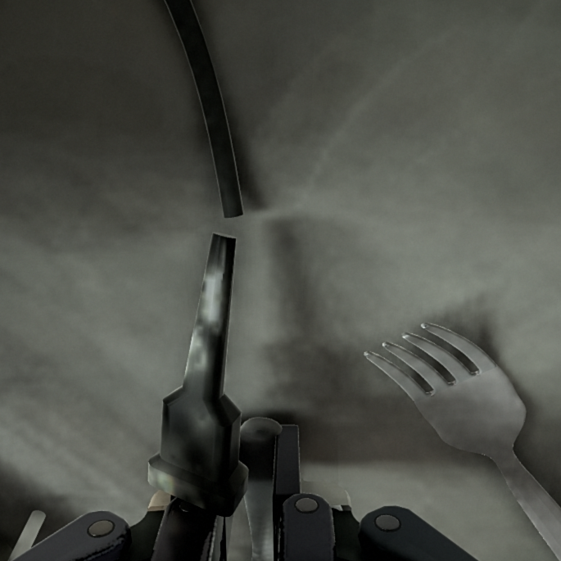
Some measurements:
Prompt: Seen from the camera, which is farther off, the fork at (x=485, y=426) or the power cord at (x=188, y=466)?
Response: the fork

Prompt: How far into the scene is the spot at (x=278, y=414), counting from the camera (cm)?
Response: 16.3 cm

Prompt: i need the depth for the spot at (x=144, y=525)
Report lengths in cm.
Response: 12.1 cm

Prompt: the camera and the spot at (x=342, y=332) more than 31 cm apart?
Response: no

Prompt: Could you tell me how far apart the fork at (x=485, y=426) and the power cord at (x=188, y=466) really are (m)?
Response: 0.091 m

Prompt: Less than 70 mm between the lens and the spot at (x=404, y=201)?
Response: no

